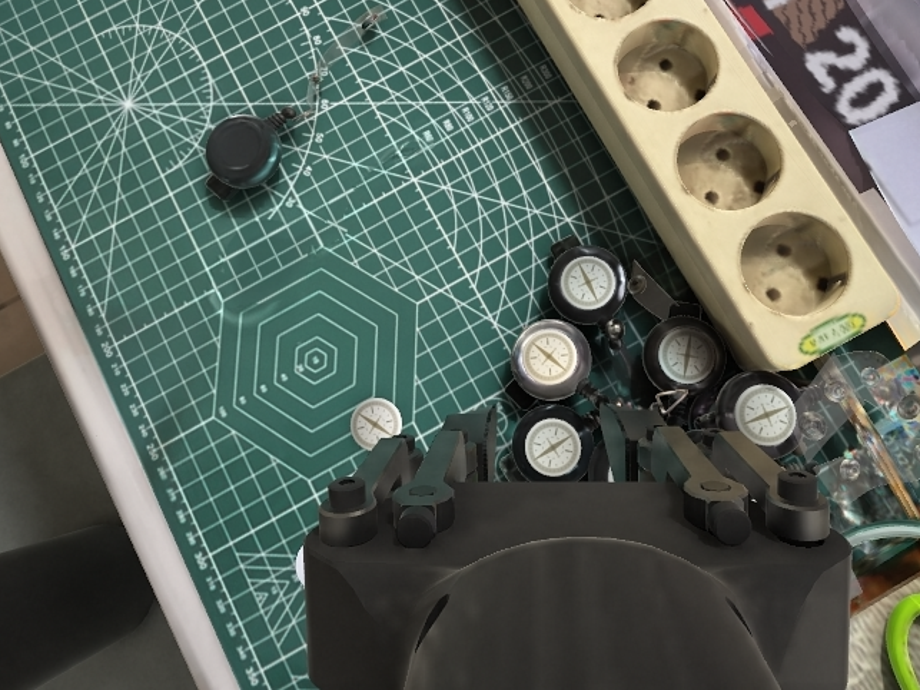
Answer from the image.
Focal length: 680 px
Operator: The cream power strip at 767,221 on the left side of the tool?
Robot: No
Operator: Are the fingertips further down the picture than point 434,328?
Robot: Yes
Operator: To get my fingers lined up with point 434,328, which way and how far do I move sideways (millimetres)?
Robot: left by 47
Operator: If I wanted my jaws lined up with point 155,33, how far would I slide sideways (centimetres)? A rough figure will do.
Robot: left by 18
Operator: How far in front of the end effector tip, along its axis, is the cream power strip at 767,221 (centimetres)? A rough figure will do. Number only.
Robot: 3
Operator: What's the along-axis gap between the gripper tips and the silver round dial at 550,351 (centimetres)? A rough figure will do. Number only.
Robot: 4
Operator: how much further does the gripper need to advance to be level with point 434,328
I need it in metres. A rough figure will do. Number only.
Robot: 0.06
